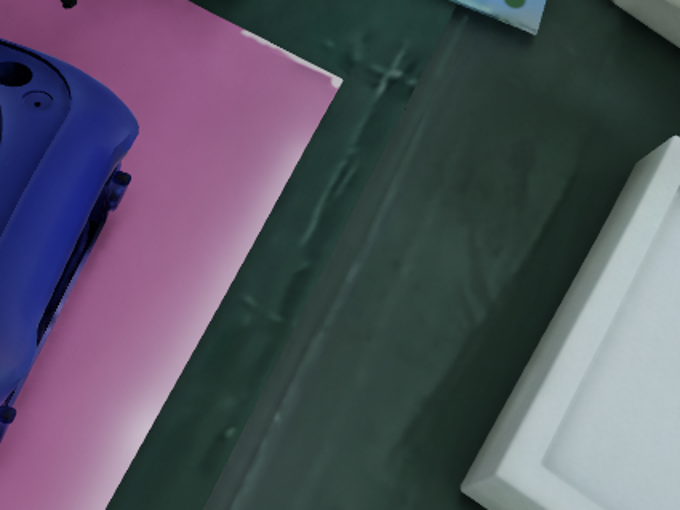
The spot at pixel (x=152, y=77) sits sixty-three centimetres from the camera.
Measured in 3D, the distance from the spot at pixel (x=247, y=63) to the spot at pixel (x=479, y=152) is sixteen centimetres.
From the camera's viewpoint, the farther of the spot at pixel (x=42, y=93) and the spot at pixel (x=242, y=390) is the spot at pixel (x=242, y=390).
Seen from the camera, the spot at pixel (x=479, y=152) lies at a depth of sixty-nine centimetres.
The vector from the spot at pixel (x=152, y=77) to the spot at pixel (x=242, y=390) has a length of twenty centimetres.
